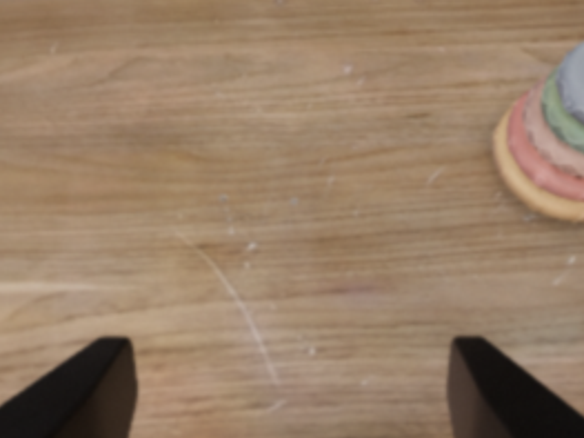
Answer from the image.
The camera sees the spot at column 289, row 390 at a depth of 13.8in.
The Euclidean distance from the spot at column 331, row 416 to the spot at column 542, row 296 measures 5.6in.
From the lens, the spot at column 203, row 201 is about 15.7in away.
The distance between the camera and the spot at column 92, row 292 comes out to 14.8in.
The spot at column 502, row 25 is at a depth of 17.7in.
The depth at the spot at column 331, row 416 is 13.5in.
